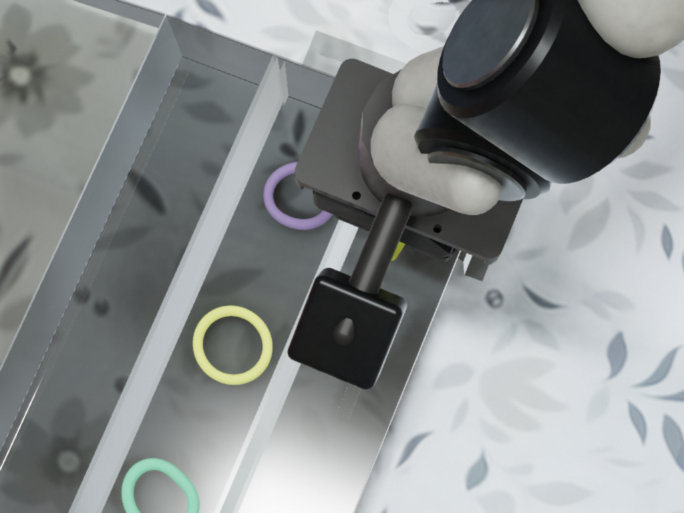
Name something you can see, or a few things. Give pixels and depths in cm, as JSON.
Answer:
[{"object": "green hair tie", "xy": [134, 476], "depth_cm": 84.8}, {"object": "yellow ring", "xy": [264, 335], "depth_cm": 86.4}, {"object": "purple ring", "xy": [279, 172], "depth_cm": 88.7}]

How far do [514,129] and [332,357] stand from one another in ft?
0.611

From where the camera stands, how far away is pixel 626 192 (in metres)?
0.889

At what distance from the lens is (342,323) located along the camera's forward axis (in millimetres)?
722

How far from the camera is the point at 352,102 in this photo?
76.0 cm

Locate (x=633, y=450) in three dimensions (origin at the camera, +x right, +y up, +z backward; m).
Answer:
(0.152, -0.101, -0.853)

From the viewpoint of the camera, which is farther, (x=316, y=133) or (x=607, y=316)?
(x=607, y=316)

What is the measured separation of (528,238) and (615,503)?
14.8 centimetres

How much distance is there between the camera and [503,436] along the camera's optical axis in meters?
0.858

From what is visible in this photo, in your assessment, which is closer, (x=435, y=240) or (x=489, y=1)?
(x=489, y=1)

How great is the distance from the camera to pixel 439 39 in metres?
0.917

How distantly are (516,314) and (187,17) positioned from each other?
0.822 ft

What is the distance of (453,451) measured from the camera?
85.7cm

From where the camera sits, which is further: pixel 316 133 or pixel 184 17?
pixel 184 17

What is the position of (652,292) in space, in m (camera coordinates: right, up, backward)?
(0.165, -0.019, -0.874)

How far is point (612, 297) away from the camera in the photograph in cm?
87.4

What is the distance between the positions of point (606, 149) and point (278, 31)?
373mm

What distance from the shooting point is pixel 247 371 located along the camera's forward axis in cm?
86.1
